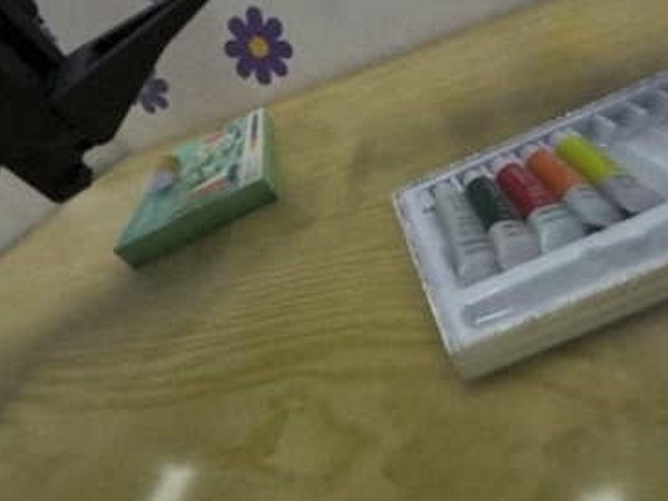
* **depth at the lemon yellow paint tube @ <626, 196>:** 4.2 inches
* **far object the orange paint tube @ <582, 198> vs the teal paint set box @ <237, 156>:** the teal paint set box
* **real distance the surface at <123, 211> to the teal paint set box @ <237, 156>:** 5.7 inches
